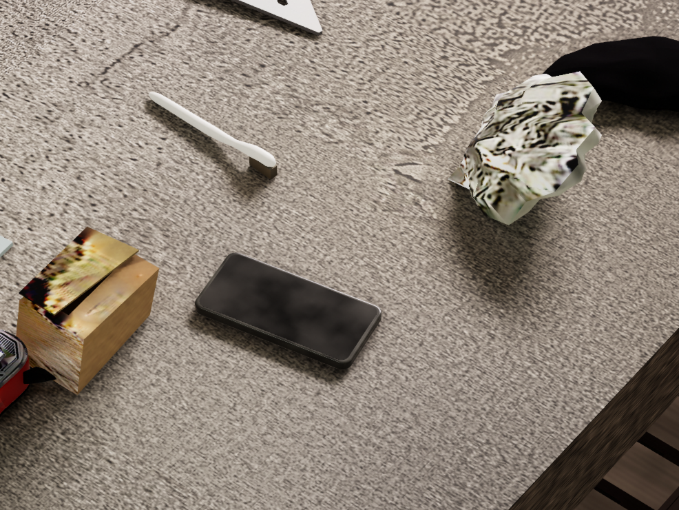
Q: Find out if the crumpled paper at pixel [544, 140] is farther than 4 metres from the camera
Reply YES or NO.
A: NO.
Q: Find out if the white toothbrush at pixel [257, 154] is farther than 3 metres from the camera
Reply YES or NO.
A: NO.
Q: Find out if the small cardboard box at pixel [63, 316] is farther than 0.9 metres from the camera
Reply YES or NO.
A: YES.
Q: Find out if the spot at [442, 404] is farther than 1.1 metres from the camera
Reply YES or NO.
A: YES.
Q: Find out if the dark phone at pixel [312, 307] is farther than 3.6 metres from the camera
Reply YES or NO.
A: NO.
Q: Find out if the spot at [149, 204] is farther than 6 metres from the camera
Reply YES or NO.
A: NO.
